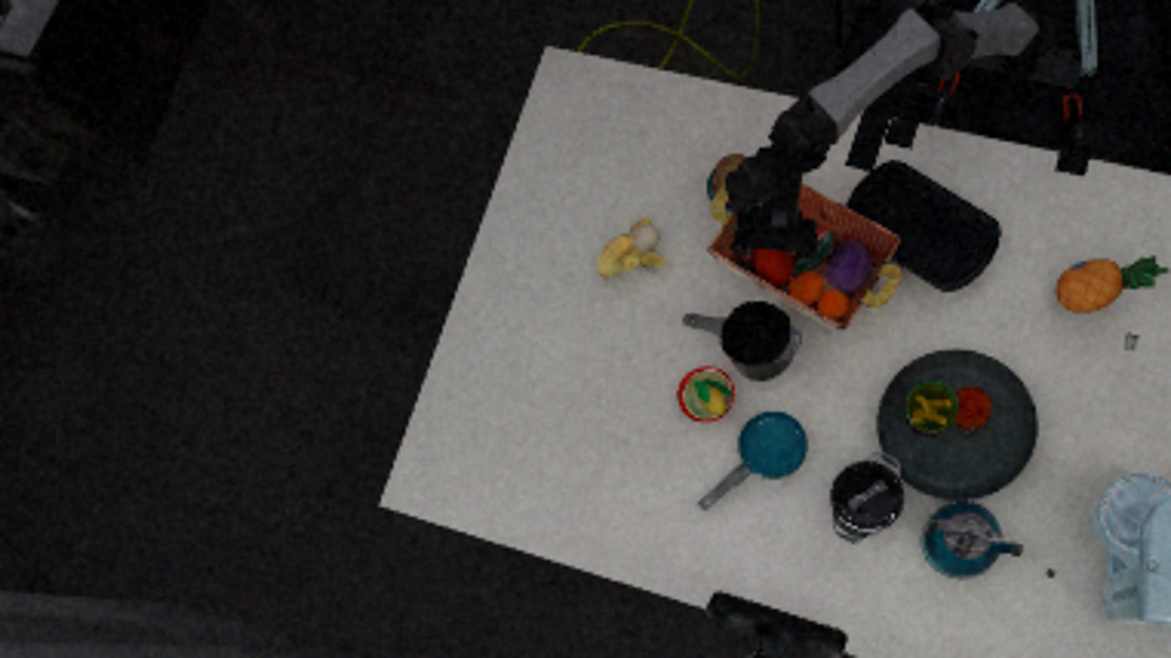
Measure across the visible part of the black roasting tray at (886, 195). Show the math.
Actual span ≈ 25.6 cm
Edge pixels: (857, 185), (986, 266)
Span in pixels = √((986 - 857)² + (266 - 185)²) = 152 px
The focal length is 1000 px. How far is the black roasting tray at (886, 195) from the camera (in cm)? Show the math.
Depth = focal length × actual span / span in pixels = 1000 × 25.6 / 152 = 168.4 cm
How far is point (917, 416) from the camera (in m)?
1.55
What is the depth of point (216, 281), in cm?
277.5
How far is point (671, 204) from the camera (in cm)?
178.0
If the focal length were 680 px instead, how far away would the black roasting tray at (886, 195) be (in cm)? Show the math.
Depth = focal length × actual span / span in pixels = 680 × 25.6 / 152 = 114.5 cm
